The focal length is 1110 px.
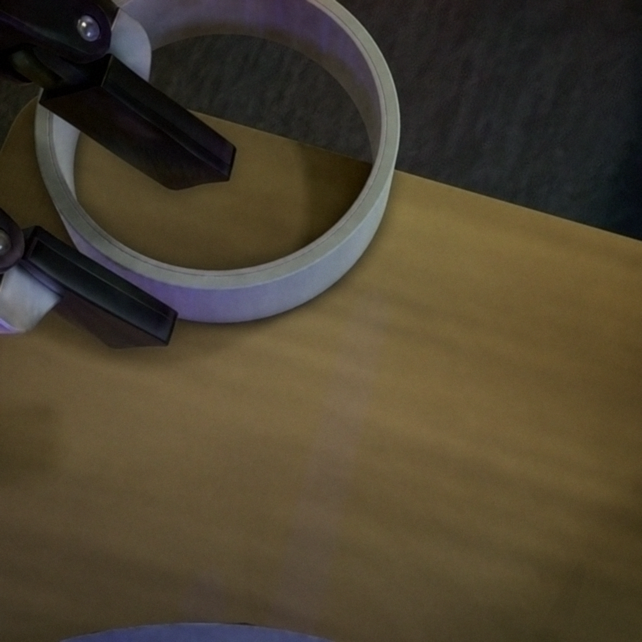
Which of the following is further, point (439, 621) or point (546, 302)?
point (546, 302)

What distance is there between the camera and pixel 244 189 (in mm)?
282

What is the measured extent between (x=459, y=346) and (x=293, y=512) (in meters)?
0.06

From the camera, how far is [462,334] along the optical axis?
10.69 inches

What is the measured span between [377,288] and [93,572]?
0.313ft

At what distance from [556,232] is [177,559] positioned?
123 millimetres

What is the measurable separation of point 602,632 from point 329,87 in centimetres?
94.0

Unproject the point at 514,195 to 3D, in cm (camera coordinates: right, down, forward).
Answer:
(19.4, -12.6, 110.7)

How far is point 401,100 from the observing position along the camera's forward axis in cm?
113.5

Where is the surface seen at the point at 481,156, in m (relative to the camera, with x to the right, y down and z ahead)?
(0.163, -0.167, 1.119)

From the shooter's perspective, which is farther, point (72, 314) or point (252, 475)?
point (252, 475)

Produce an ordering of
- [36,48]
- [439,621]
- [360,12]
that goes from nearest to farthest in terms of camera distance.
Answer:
1. [36,48]
2. [439,621]
3. [360,12]

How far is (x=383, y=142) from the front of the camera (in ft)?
0.85

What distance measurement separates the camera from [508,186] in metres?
1.11

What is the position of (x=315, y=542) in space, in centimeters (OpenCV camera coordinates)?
(-0.1, 5.1, 25.6)

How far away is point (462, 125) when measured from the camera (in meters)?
1.13

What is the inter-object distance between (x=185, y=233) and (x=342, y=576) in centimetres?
9.3

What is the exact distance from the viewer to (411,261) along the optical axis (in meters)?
0.28

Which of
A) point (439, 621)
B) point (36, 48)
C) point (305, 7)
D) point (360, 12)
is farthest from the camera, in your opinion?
point (360, 12)

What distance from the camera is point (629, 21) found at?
1.17 meters

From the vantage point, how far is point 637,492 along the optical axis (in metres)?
0.26

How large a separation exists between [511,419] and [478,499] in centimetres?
2.1

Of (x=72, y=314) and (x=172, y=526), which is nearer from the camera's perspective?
(x=72, y=314)
